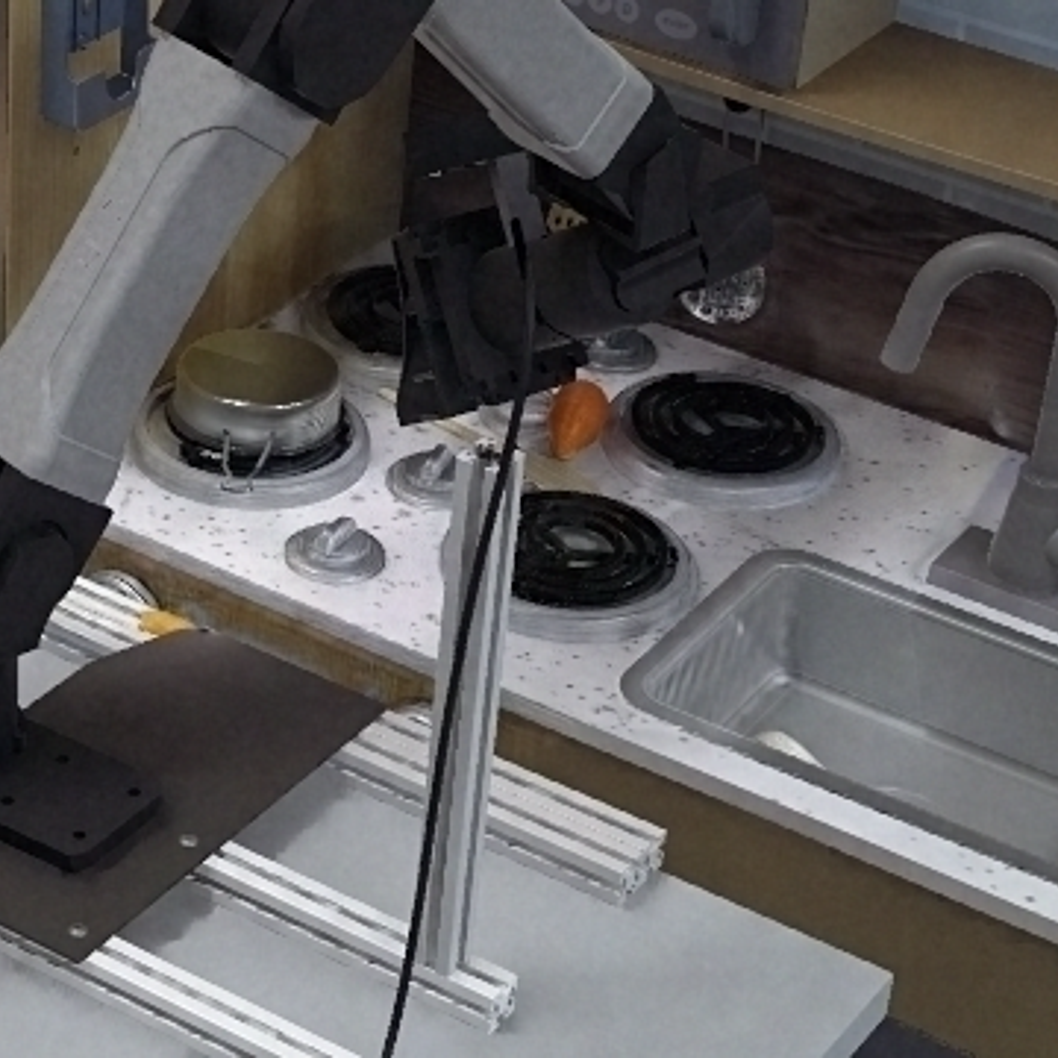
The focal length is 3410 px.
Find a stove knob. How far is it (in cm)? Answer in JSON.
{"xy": [351, 551], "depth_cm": 176.3}
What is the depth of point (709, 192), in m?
1.70
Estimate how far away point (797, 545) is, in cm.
181.6
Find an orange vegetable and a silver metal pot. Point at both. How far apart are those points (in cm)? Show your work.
Orange vegetable: pixel (583, 407), depth ≈ 186.9 cm
Silver metal pot: pixel (254, 398), depth ≈ 181.5 cm
Difference across the image ≈ 17.9 cm
Depth difference = 186.9 − 181.5 = 5.4 cm
Total distance = √(difference across the image² + depth difference²) = √(17.9² + 5.4²) = 18.7 cm
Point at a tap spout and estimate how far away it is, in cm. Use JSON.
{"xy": [965, 254], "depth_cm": 169.3}
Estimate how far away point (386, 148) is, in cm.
205.0
